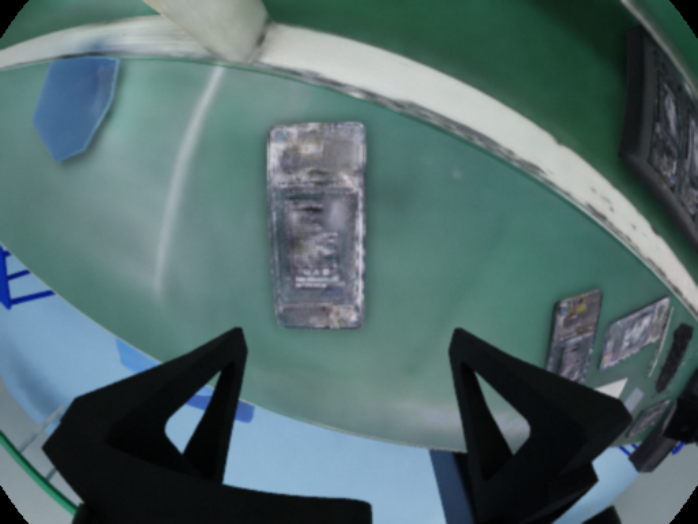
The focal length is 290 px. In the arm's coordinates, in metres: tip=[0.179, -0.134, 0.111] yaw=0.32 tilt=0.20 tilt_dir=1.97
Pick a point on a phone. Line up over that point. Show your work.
Phone: at (315, 298)
Going straight down, the gripper lands at: (350, 269)
Offset right in the image ≈ -0.028 m
Offset up in the image ≈ -0.024 m
Image right, in the arm's axes = (cos(yaw), sin(yaw)) = (cos(0.32), sin(0.32)) = (0.949, 0.315)
Image up, in the arm's axes = (-sin(yaw), cos(yaw)) = (-0.315, 0.949)
Move = offset right · image right + offset up · image up = -0.028 · (0.949, 0.315) + (-0.024) · (-0.315, 0.949) = (-0.019, -0.032) m
Target = tip + move = (0.179, -0.134) + (-0.019, -0.032) = (0.160, -0.166) m
Length of the move = √((-0.019)² + (-0.032)²) = 0.037 m
Lined up before moving (within 0.02 m)? 0.037 ≥ 0.02, so no
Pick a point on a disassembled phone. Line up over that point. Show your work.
Disassembled phone: at (567, 358)
Going straight down, the gripper lands at: (350, 269)
Offset right in the image ≈ 0.244 m
Offset up in the image ≈ -0.105 m
Image right, in the arm's axes = (cos(yaw), sin(yaw)) = (cos(0.32), sin(0.32)) = (0.949, 0.315)
Image up, in the arm's axes = (-sin(yaw), cos(yaw)) = (-0.315, 0.949)
Move = offset right · image right + offset up · image up = 0.244 · (0.949, 0.315) + (-0.105) · (-0.315, 0.949) = (0.265, -0.023) m
Target = tip + move = (0.179, -0.134) + (0.265, -0.023) = (0.444, -0.157) m
Length of the move = √(0.265² + (-0.023)²) = 0.266 m
Lined up before moving (within 0.02 m)? 0.266 ≥ 0.02, so no
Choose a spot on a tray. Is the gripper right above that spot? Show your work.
Tray: at (638, 145)
Going straight down, the gripper lands at: (350, 269)
Offset right in the image ≈ 0.303 m
Offset up in the image ≈ 0.136 m
Image right, in the arm's axes = (cos(yaw), sin(yaw)) = (cos(0.32), sin(0.32)) = (0.949, 0.315)
Image up, in the arm's axes = (-sin(yaw), cos(yaw)) = (-0.315, 0.949)
Move = offset right · image right + offset up · image up = 0.303 · (0.949, 0.315) + 0.136 · (-0.315, 0.949) = (0.245, 0.225) m
Target = tip + move = (0.179, -0.134) + (0.245, 0.225) = (0.424, 0.091) m
Length of the move = √(0.245² + 0.225²) = 0.333 m
Lined up (within 0.02 m)? 0.333 ≥ 0.02, so no
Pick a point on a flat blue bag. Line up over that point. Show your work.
Flat blue bag: at (89, 97)
Going straight down, the gripper lands at: (350, 269)
Offset right in the image ≈ -0.266 m
Offset up in the image ≈ 0.180 m
Image right, in the arm's axes = (cos(yaw), sin(yaw)) = (cos(0.32), sin(0.32)) = (0.949, 0.315)
Image up, in the arm's axes = (-sin(yaw), cos(yaw)) = (-0.315, 0.949)
Move = offset right · image right + offset up · image up = -0.266 · (0.949, 0.315) + 0.180 · (-0.315, 0.949) = (-0.309, 0.087) m
Target = tip + move = (0.179, -0.134) + (-0.309, 0.087) = (-0.130, -0.047) m
Length of the move = √((-0.309)² + 0.087²) = 0.321 m
Lined up before moving (within 0.02 m)? 0.321 ≥ 0.02, so no
